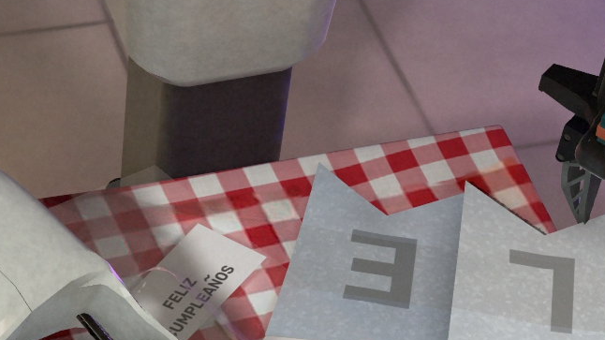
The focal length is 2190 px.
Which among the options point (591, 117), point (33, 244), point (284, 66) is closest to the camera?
point (33, 244)

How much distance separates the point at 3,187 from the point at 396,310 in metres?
0.45

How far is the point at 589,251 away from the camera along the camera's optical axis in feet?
4.87

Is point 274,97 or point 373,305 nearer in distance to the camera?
point 373,305

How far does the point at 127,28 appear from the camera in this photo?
152.7cm

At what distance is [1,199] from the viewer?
1055 millimetres

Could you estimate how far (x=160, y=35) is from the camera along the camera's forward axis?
1.50 metres

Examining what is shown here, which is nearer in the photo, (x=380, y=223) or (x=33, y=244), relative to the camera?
(x=33, y=244)

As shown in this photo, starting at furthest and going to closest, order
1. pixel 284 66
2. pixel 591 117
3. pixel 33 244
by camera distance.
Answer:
pixel 284 66
pixel 591 117
pixel 33 244

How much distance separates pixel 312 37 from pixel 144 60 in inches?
4.73

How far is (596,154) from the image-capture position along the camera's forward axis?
1.36m

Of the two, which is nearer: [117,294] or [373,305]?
[117,294]

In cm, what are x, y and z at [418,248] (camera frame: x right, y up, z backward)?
(7.9, -5.4, -149.4)

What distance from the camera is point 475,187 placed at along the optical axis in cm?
151.3

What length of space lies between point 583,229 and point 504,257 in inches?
2.57

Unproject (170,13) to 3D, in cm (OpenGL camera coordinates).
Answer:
(-8.9, 10.6, -148.4)

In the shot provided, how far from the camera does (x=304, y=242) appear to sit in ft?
4.88

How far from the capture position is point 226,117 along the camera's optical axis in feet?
5.26

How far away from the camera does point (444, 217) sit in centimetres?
151.7

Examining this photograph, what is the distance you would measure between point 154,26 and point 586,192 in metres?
0.32

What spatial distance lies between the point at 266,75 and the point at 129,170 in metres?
0.18

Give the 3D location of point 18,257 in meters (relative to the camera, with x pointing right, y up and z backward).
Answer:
(-0.136, -0.042, -1.043)

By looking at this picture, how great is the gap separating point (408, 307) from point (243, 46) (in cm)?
22.2
